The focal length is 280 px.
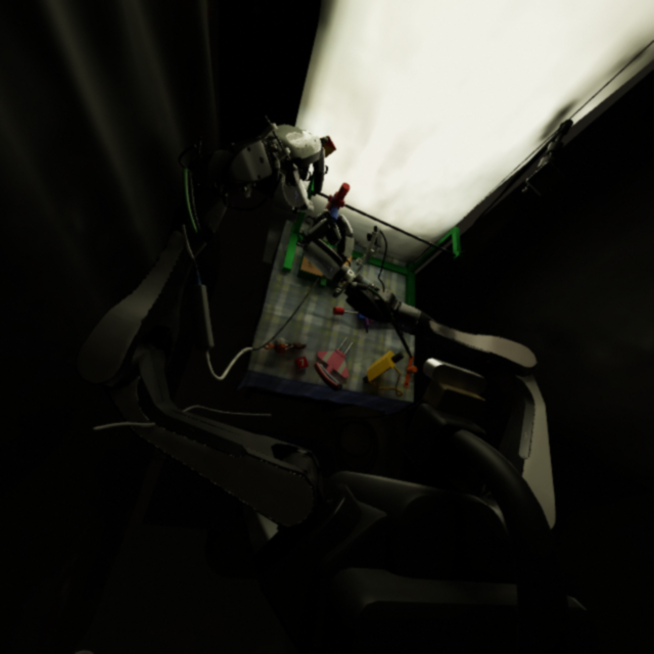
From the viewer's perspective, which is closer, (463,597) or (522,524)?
(522,524)

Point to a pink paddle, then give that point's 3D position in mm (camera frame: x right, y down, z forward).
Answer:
[332,357], at (16, 87, 813)

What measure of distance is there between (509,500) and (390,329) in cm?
68.8

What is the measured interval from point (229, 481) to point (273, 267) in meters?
0.659

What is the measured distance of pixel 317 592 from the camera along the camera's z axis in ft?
0.894

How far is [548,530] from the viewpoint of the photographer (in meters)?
0.234

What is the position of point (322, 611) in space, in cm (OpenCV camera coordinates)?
(-0.4, 26.8, 26.5)

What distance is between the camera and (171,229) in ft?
1.248

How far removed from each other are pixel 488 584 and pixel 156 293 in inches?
19.96

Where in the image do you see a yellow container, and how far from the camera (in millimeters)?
(383, 366), 755 millimeters

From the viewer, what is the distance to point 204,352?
399mm

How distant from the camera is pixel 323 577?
275 mm

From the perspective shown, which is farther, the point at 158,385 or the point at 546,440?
the point at 546,440

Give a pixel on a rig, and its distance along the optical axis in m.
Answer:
(411,282), 0.991 m

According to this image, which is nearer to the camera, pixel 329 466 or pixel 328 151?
pixel 328 151

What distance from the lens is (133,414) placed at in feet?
1.117

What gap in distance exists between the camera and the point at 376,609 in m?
0.231

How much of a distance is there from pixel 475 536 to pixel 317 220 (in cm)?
61.2

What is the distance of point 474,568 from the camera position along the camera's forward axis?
0.995 feet

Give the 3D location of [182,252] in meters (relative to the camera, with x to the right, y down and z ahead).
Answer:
(-0.195, -0.100, 0.379)
